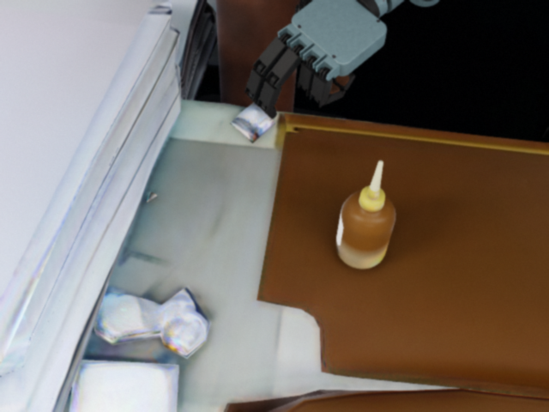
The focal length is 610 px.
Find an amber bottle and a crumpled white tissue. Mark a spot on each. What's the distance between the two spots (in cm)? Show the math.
Amber bottle: at (362, 250), depth ≈ 77.2 cm
Crumpled white tissue: at (122, 324), depth ≈ 73.9 cm
Gap across the image ≈ 31.0 cm
Depth gap = 77.2 - 73.9 = 3.3 cm
Total distance = sqrt(gap across the image^2 + depth gap^2) = sqrt(31.0^2 + 3.3^2) = 31.2 cm
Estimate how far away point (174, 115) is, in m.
0.919
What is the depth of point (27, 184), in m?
0.639
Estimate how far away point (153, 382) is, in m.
0.691
